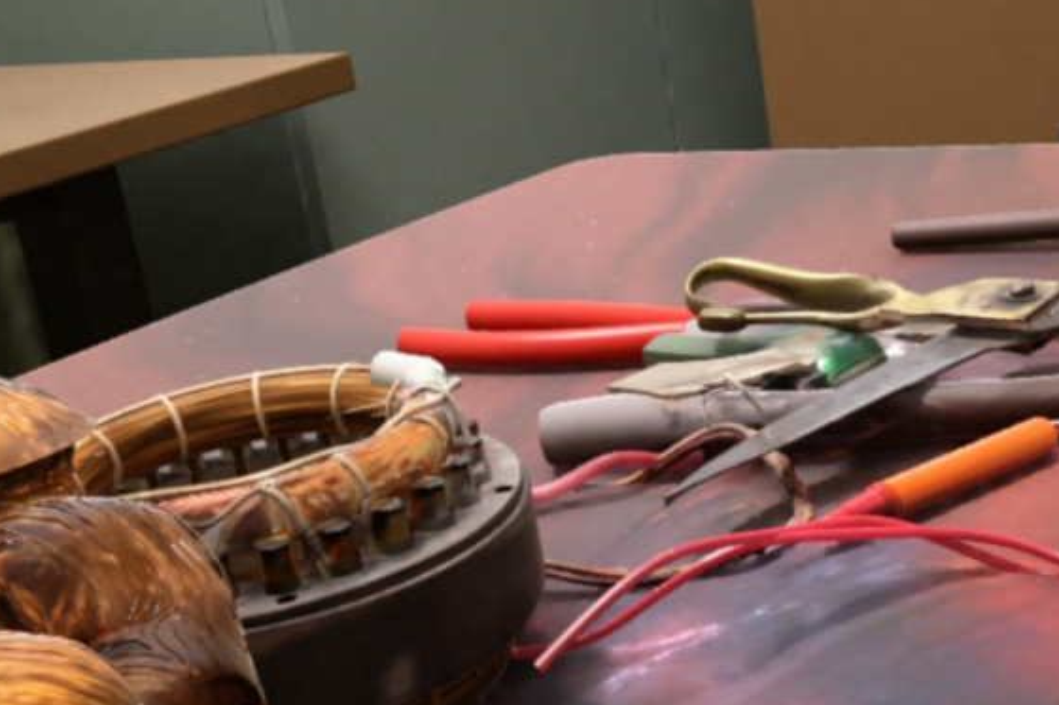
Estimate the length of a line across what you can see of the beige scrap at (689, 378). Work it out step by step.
Actual size ≈ 5.9 cm
Edge pixels: (607, 388), (816, 363)
Size in the image = √((816 - 607)² + (388 - 363)²) = 210 px
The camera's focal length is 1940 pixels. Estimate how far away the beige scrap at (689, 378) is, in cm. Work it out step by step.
Depth = focal length · actual size / size in the image = 1940 · 5.9 / 210 = 54.5 cm
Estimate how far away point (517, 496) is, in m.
0.411
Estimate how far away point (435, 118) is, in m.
1.631
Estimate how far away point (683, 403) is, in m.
0.526
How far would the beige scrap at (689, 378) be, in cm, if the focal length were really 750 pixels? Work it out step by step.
Depth = focal length · actual size / size in the image = 750 · 5.9 / 210 = 21.1 cm
